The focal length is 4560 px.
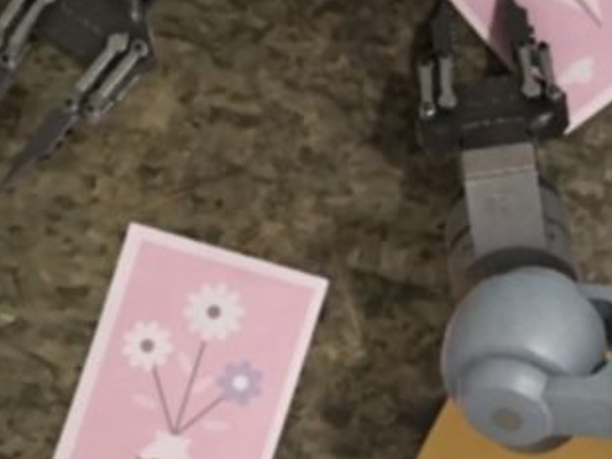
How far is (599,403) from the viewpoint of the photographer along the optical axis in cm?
259.2

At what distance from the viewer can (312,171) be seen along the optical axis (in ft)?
9.300

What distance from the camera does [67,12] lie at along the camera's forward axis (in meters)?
2.683

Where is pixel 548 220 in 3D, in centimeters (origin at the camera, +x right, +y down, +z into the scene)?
(14.2, -0.5, 267.9)

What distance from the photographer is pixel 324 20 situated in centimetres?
286.0

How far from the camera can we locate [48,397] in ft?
9.206

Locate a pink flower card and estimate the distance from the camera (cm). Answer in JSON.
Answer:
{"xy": [228, 357], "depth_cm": 280.3}

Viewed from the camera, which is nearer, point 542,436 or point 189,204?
point 542,436

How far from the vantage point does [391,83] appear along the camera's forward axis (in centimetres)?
284.7

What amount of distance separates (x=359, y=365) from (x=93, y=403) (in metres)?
0.165

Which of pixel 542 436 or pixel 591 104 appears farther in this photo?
pixel 591 104

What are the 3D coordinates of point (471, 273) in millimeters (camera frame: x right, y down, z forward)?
(97, 26, 2669)

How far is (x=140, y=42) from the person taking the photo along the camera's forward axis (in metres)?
2.669

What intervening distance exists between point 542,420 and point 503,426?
0.080 ft

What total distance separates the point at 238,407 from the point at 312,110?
0.639 ft

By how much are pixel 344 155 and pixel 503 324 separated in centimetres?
26.5

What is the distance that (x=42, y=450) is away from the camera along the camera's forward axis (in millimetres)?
2797
